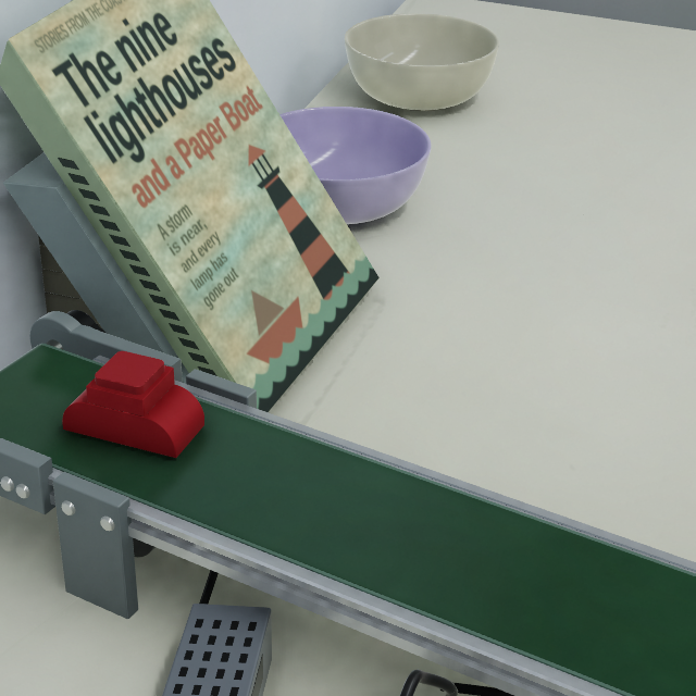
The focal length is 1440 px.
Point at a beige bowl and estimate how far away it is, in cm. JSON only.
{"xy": [410, 73], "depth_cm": 115.8}
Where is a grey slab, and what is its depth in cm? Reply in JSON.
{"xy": [126, 318], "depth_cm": 79.9}
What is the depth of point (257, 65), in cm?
115.1
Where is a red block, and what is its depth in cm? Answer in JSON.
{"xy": [139, 412], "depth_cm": 66.9}
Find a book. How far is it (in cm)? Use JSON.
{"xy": [228, 303], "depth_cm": 81.3}
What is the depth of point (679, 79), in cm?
128.0
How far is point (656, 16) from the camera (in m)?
1.56
